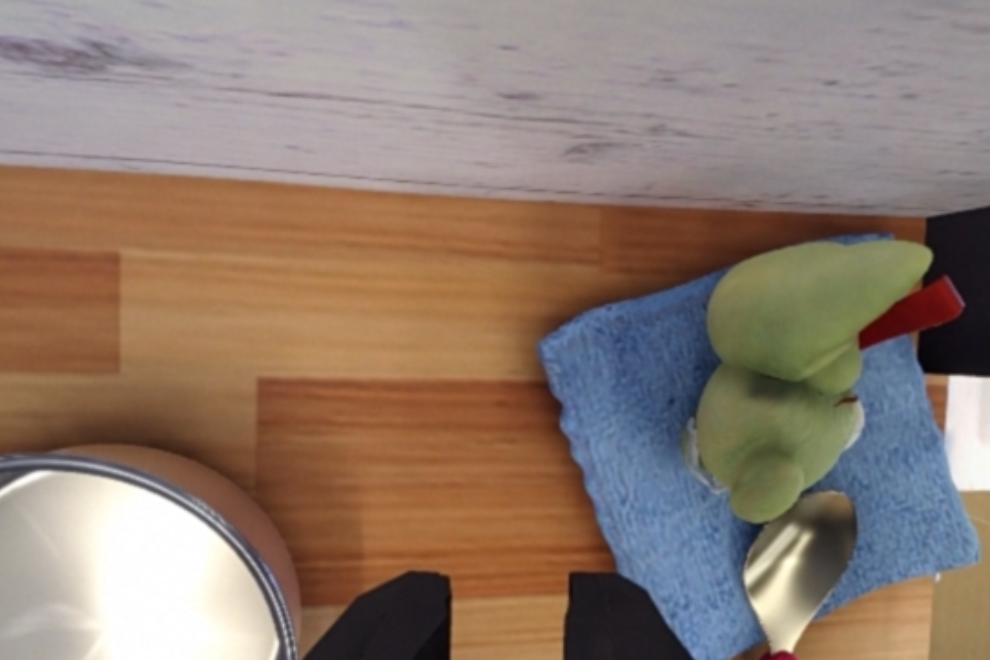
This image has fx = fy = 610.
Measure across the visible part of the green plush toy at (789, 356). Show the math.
Physical size ≈ 6.8 cm
Edge pixels: (693, 473), (886, 241)
Size in the image = √((886 - 693)² + (473 - 241)²) = 302 px
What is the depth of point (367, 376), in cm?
15.6
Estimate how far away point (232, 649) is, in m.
0.152
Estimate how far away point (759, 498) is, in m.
0.120
